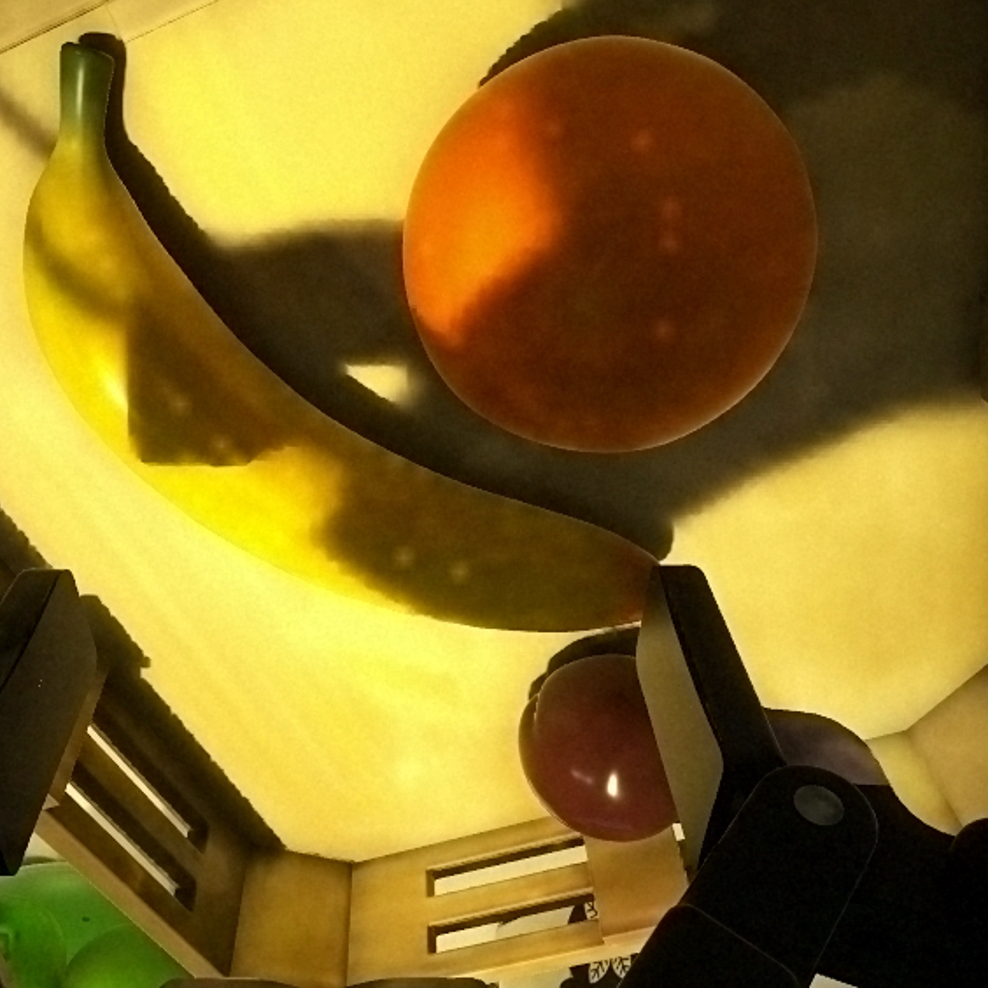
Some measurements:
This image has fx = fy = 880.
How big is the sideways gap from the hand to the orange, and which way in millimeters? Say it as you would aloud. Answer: right by twenty-seven millimetres
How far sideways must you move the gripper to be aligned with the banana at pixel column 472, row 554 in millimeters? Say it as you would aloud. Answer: right by twenty-one millimetres
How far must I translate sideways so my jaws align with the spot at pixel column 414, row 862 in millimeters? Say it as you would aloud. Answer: right by seven millimetres
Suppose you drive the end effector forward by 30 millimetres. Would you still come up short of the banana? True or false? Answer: true
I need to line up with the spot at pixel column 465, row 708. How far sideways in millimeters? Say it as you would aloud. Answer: right by twenty-three millimetres
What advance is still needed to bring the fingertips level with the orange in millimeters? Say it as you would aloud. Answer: twelve millimetres
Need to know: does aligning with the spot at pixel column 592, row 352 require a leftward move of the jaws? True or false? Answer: false
